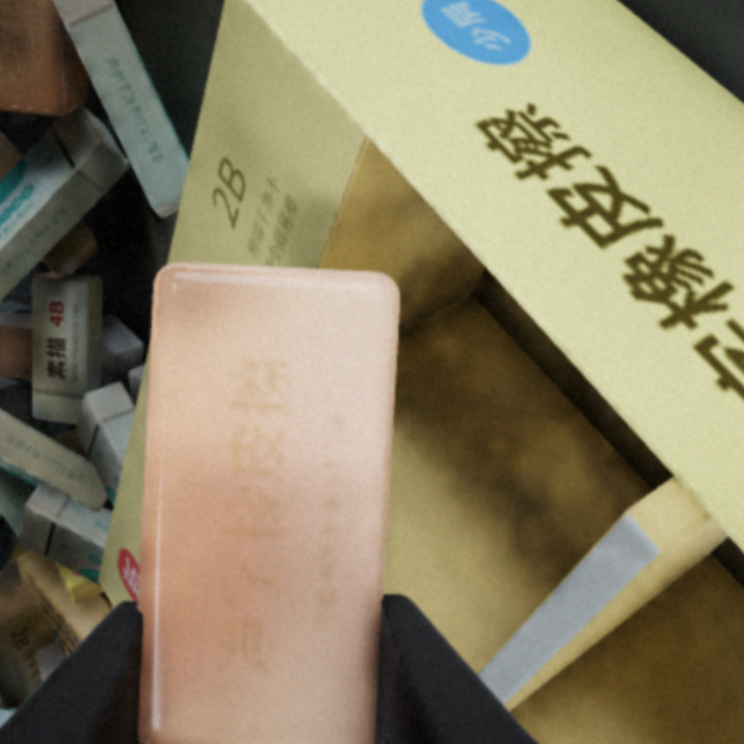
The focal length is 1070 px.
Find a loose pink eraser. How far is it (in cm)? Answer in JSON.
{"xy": [286, 503], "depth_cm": 10.6}
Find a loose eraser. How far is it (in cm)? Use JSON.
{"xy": [77, 152], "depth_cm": 27.8}
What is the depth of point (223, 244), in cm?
17.0
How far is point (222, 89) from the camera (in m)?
0.157
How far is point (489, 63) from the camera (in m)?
0.146
